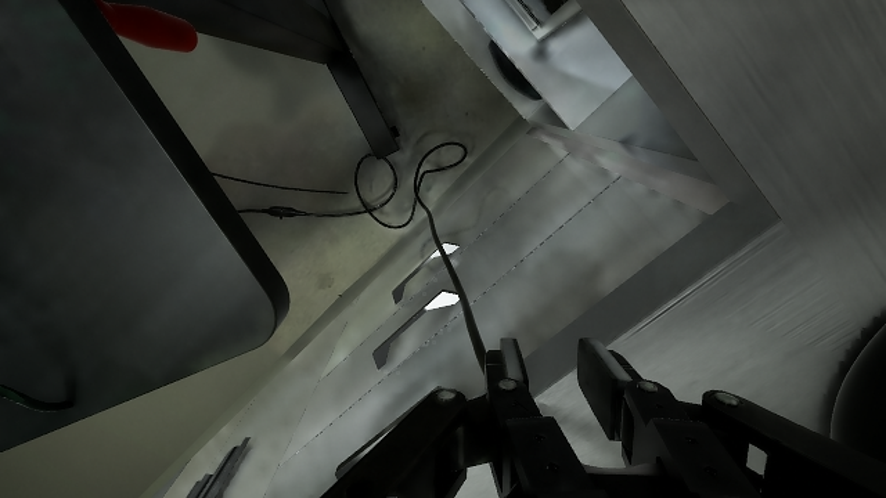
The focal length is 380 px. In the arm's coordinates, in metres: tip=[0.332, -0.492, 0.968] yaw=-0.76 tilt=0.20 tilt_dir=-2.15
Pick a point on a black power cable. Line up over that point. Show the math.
Black power cable: at (478, 345)
Where the gripper would land: (466, 139)
Gap right in the image ~ -0.022 m (as if seen from straight overhead; perspective puts the point's pixel right of the landing spot)
Gap up in the image ~ -0.069 m
Image right, in the arm's axes = (cos(yaw), sin(yaw)) = (cos(-0.76), sin(-0.76)) = (0.725, -0.689)
Image up, in the arm's axes = (-sin(yaw), cos(yaw)) = (0.689, 0.725)
Move = gap right * image right + gap up * image up = -0.022 * (0.725, -0.689) + (-0.069) * (0.689, 0.725) = (-0.063, -0.035) m
Target = tip + move = (0.332, -0.492) + (-0.063, -0.035) = (0.269, -0.527) m
Distance to move = sqrt((-0.063)**2 + (-0.035)**2) = 0.072 m
Lined up already (within 0.02 m)? 0.072 >= 0.02, so no
